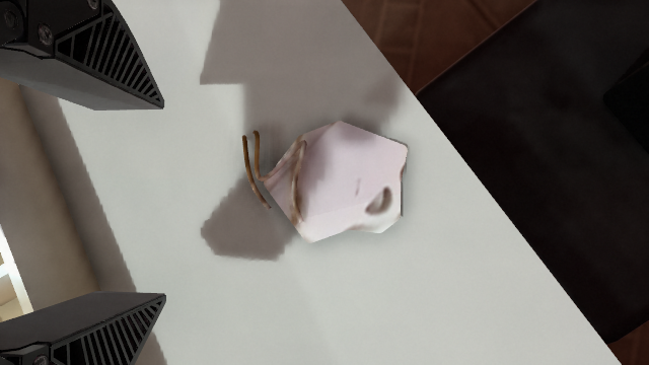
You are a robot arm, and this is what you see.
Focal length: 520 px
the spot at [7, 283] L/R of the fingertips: left
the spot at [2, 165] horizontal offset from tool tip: left by 7.5 centimetres
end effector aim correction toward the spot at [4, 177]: left by 7.3 centimetres; up by 1.0 centimetres
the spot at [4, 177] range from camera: 22.5 centimetres
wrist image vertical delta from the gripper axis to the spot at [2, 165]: up by 1.5 centimetres
